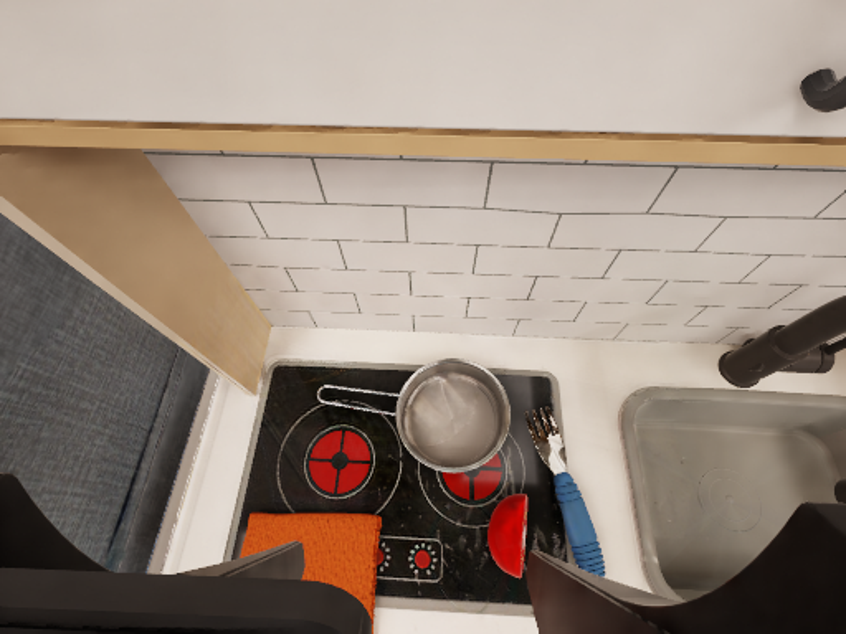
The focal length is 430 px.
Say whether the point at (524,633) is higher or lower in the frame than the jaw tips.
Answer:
lower
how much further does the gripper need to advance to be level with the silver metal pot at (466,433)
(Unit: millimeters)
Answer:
215 millimeters
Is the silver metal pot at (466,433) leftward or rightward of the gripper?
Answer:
right
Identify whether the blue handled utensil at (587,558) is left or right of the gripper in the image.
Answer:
right
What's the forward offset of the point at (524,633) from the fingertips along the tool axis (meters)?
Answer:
0.110 meters
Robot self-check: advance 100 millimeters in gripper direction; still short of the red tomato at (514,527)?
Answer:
yes
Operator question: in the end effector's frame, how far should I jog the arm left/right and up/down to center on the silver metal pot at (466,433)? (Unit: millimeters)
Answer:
36 millimeters right and 110 millimeters down
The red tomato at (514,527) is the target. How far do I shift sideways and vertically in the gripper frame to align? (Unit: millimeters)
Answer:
64 millimeters right and 125 millimeters down
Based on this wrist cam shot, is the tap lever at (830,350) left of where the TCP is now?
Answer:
no
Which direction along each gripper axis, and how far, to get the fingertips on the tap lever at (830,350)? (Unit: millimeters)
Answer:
336 millimeters right, 31 millimeters down and 228 millimeters forward
